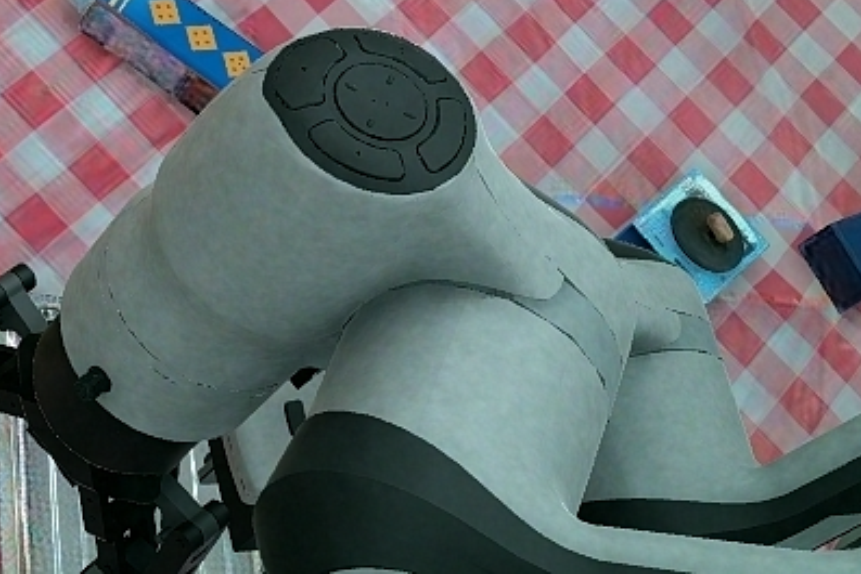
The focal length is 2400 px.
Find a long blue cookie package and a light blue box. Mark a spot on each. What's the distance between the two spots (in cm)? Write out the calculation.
Long blue cookie package: pixel (165, 22), depth ≈ 155.3 cm
Light blue box: pixel (656, 232), depth ≈ 165.1 cm
Offset in the image plane ≈ 36.7 cm
Depth offset = 165.1 - 155.3 = 9.8 cm
Total distance = √(offset in the image plane² + depth offset²) = √(36.7² + 9.8²) = 38.0 cm
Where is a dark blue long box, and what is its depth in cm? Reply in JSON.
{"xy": [840, 295], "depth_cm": 171.2}
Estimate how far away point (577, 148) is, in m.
1.698
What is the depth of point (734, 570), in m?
0.741
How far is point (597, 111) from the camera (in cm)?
172.5
